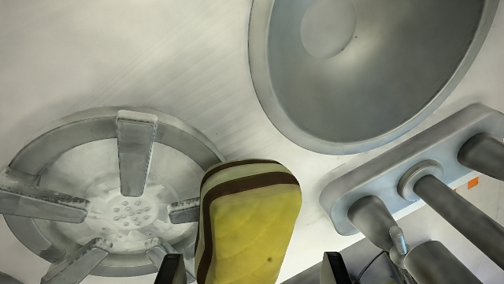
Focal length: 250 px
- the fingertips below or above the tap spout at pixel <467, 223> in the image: below
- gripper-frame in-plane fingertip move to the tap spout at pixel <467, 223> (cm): right: 13.8, down: 1.7
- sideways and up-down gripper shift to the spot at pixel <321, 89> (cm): right: 6.0, up: 4.6
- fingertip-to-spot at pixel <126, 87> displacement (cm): left: 6.6, up: 6.9, forward: 4.8
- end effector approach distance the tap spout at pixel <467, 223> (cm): 3.8
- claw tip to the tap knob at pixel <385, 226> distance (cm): 11.2
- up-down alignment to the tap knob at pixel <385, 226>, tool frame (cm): down: 3.2
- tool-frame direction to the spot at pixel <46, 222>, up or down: down
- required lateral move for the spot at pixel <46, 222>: left
